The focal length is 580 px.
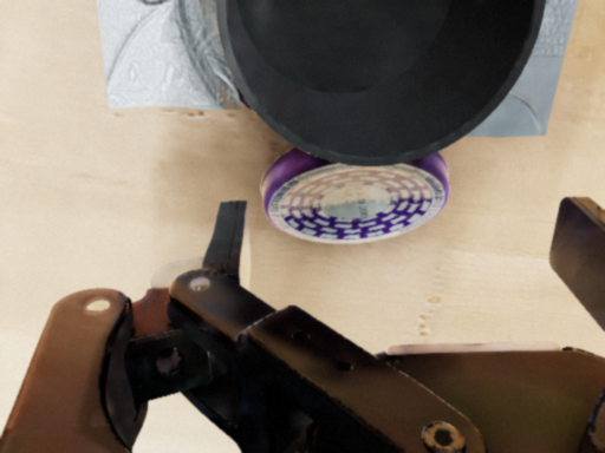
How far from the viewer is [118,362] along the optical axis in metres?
0.097

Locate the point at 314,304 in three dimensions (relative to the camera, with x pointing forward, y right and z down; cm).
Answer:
(25.5, 0.5, 3.4)

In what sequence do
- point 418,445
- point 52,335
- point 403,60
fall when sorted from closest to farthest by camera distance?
1. point 418,445
2. point 52,335
3. point 403,60

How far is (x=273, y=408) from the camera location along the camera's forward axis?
0.317 ft

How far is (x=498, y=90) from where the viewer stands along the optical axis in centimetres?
15.0

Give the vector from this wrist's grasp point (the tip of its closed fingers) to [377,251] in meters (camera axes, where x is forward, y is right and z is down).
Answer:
(0.074, 0.005, 0.016)

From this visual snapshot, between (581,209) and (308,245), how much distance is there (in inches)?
4.59

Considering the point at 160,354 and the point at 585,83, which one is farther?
the point at 585,83

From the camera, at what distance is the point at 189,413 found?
0.278m

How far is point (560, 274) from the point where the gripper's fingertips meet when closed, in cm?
4.9

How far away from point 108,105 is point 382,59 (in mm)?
100

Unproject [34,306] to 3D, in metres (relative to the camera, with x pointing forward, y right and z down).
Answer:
(0.247, -0.113, 0.034)

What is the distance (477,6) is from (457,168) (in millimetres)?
71

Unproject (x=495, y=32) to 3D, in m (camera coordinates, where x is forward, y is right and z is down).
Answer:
(0.162, 0.053, -0.054)

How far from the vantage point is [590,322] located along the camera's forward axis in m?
0.270

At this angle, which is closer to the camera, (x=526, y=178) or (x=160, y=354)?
(x=160, y=354)

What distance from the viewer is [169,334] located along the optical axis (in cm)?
10.9

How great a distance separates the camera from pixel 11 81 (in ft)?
0.674

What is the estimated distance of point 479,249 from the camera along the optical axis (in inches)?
9.78

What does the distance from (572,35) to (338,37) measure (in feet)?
0.281

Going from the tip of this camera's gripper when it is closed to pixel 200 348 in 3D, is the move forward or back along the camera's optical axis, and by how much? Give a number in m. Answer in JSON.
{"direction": "back", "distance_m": 0.059}

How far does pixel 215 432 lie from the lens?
28.5 centimetres

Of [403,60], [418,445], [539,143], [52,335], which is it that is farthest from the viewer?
[539,143]

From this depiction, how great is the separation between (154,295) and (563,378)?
0.076 metres

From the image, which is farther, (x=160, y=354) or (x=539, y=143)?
(x=539, y=143)

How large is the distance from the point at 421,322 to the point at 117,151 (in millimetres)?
149

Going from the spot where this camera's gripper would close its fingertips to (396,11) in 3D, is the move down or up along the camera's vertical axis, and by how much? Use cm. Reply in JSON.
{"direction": "up", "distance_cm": 6.8}
